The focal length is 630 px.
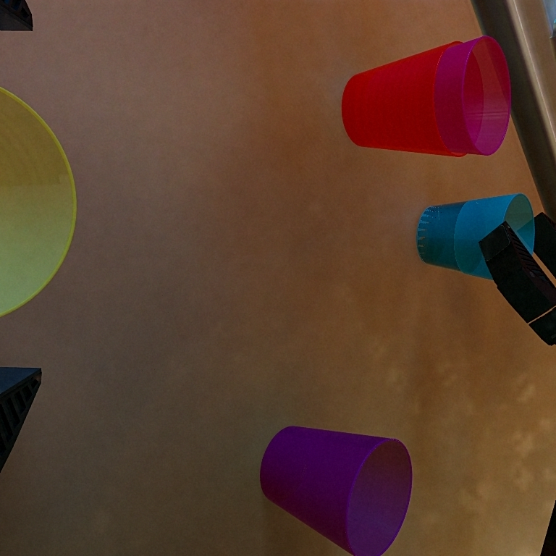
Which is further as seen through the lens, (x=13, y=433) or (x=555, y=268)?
(x=555, y=268)

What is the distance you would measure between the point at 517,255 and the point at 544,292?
3.3cm

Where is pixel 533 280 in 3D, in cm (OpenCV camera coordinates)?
(18.7, 0.2, 45.9)

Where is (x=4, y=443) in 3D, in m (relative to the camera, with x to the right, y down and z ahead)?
(-0.071, 0.043, 0.164)

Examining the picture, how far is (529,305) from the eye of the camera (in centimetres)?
46.3

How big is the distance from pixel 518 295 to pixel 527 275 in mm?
16

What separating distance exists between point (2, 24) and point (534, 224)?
48.7 cm

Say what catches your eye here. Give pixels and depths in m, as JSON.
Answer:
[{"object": "purple plastic cup", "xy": [369, 483], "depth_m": 0.443}, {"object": "pink plastic cup", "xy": [460, 90], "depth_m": 0.390}, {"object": "red plastic cup", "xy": [385, 114], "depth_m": 0.434}]

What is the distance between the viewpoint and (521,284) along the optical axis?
1.516 feet

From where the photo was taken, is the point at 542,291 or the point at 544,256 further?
the point at 544,256

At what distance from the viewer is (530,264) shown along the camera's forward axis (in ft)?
1.547

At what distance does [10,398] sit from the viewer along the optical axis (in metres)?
0.167

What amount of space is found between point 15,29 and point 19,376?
0.316 feet

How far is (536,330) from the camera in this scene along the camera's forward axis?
466 millimetres

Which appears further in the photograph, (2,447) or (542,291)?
(542,291)

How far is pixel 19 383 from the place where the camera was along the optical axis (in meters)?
0.172

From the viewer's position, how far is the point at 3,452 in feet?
0.537

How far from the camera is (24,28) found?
0.567 feet
